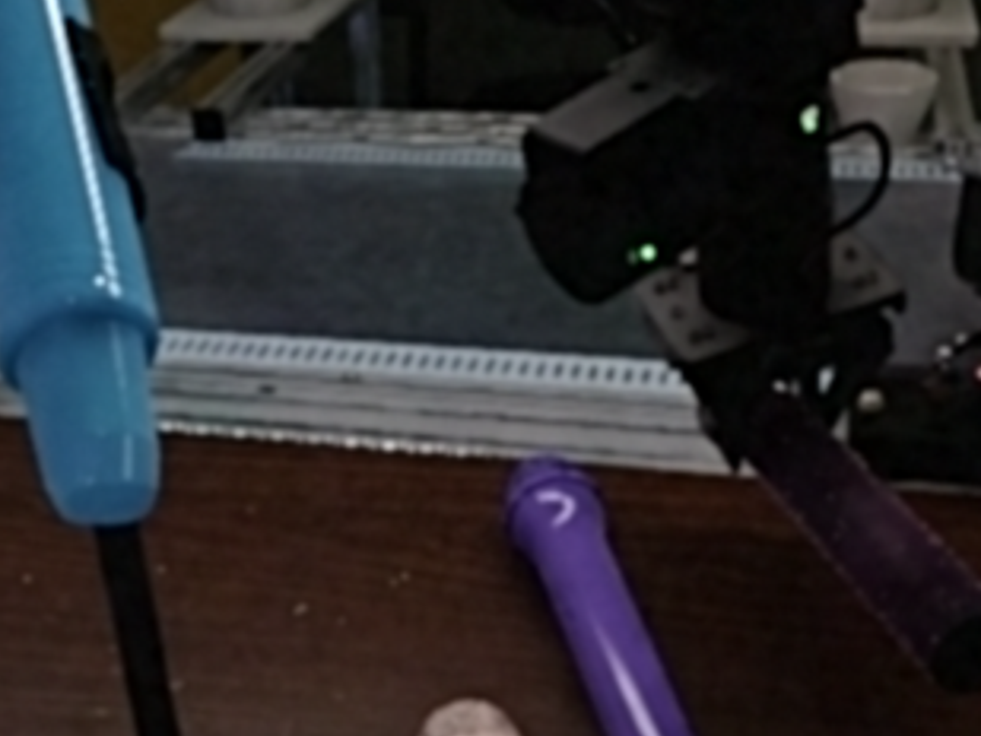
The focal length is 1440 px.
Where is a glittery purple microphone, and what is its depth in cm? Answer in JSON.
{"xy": [842, 496], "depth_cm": 60.3}
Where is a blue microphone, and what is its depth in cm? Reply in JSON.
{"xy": [93, 341], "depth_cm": 26.9}
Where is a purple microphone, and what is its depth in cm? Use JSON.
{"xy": [566, 499], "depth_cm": 70.1}
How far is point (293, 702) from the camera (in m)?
0.658
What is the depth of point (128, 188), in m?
0.308
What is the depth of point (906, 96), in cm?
117.5
